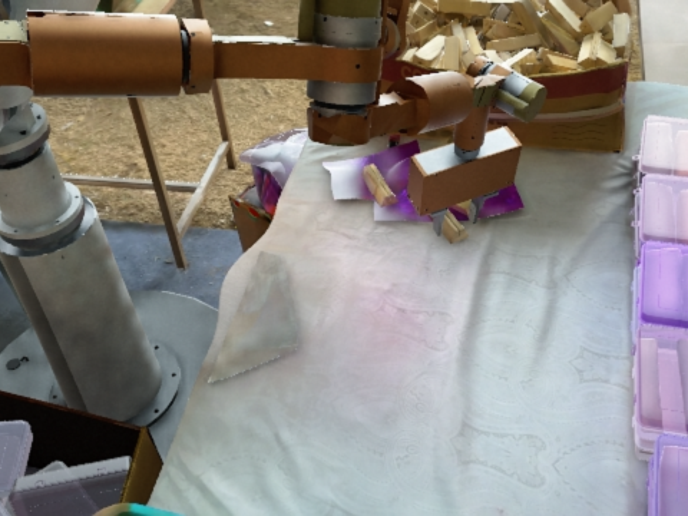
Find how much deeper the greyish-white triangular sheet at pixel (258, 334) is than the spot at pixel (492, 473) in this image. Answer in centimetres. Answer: 19.5 centimetres.
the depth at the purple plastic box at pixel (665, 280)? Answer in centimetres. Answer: 103.3 centimetres.
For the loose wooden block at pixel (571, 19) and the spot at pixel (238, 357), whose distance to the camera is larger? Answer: The loose wooden block at pixel (571, 19).
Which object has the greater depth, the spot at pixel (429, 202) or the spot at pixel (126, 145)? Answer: The spot at pixel (126, 145).
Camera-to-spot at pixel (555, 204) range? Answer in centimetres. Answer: 128.4 centimetres.
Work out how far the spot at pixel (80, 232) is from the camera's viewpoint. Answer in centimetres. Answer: 126.2 centimetres.
